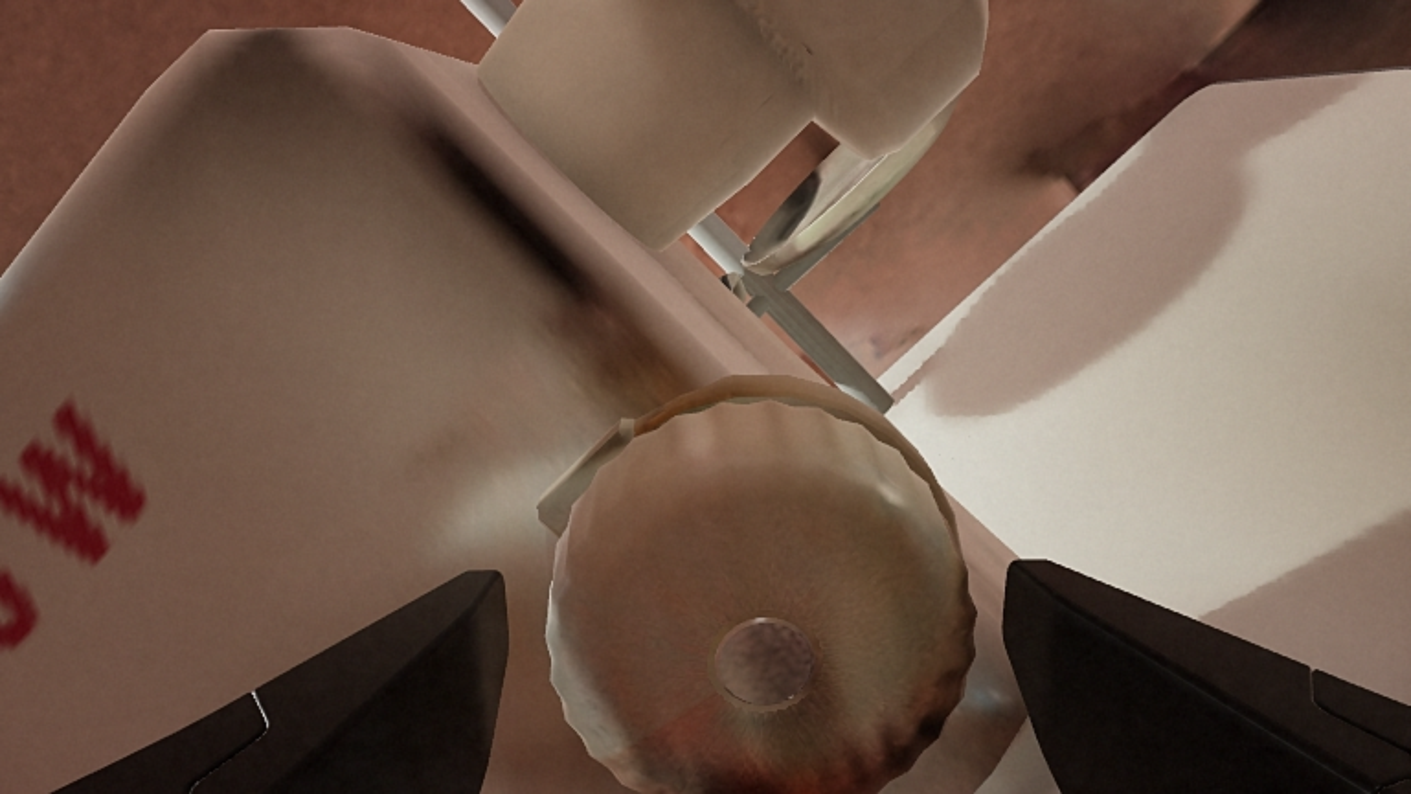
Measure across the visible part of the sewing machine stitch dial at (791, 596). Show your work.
Physical size ≈ 4.3 cm
Endpoints: (549, 596), (971, 596)
Apparent size = 971 - 549 = 422 px
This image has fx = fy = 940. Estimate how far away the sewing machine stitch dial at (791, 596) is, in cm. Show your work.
Depth = focal length * physical size / apparent size = 940 * 4.3 / 422 = 9.6 cm
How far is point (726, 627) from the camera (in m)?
0.096
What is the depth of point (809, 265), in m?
0.443
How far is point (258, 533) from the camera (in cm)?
11.8
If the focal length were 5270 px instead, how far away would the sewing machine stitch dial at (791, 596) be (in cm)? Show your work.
Depth = focal length * physical size / apparent size = 5270 * 4.3 / 422 = 53.7 cm
